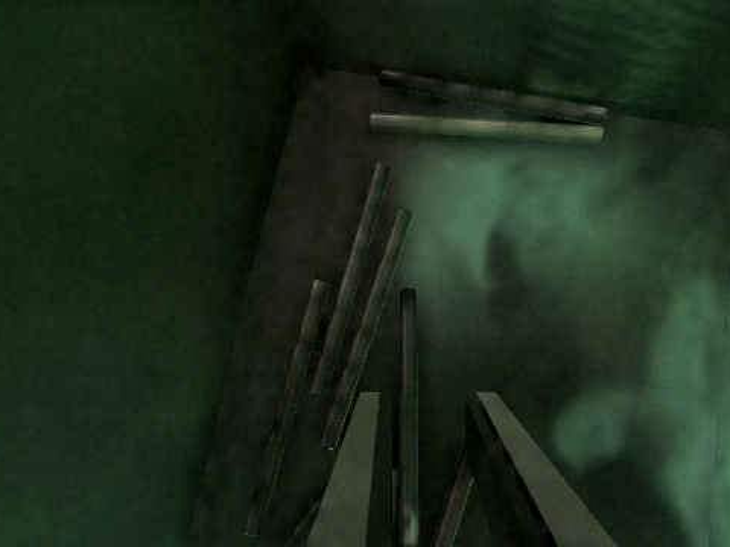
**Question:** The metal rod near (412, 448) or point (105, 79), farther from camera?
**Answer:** metal rod near (412, 448)

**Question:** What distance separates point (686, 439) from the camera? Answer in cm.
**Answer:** 12.0

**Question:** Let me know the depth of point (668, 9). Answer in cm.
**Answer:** 9.9

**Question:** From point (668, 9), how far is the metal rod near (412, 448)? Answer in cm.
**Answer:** 15.2

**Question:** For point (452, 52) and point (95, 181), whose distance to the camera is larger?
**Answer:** point (452, 52)

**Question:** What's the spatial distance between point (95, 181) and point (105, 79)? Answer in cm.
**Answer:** 2.0

